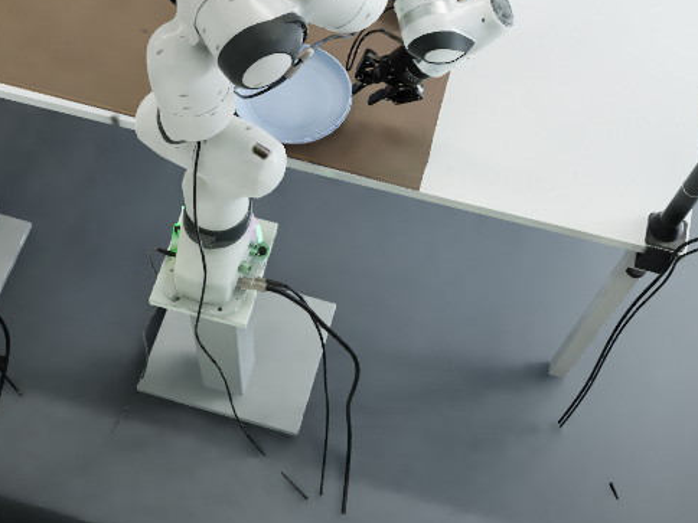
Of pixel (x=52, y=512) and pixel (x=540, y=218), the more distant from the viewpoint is pixel (x=52, y=512).
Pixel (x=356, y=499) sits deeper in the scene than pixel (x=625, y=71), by 0.35 m.
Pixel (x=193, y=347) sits 2.42 m from the camera.
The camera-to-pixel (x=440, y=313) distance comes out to 2.53 m.
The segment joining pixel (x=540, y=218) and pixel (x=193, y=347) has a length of 0.99 m.
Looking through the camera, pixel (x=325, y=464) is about 2.33 m away.
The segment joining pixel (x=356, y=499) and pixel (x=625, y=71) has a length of 1.11 m.
